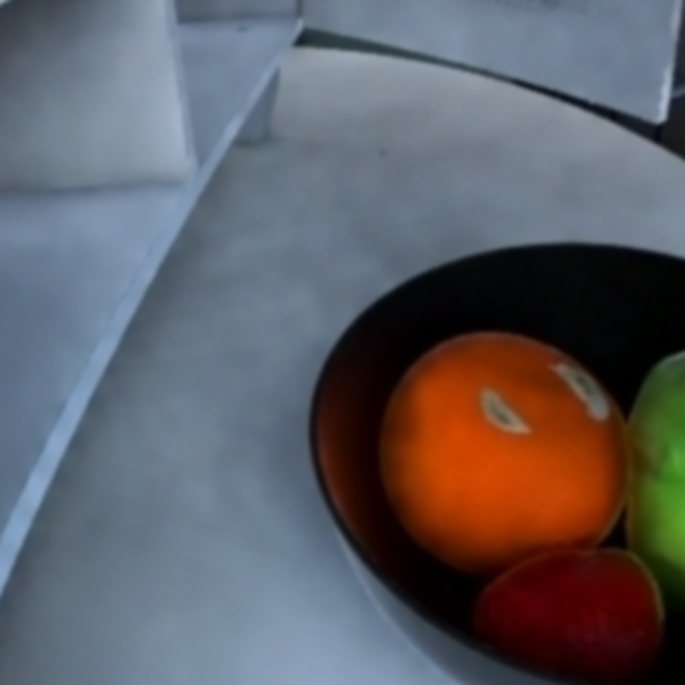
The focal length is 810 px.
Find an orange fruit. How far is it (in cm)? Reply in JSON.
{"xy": [480, 455], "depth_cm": 20.0}
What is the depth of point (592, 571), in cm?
18.8
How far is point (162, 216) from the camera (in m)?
0.27
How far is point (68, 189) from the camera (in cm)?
28.7
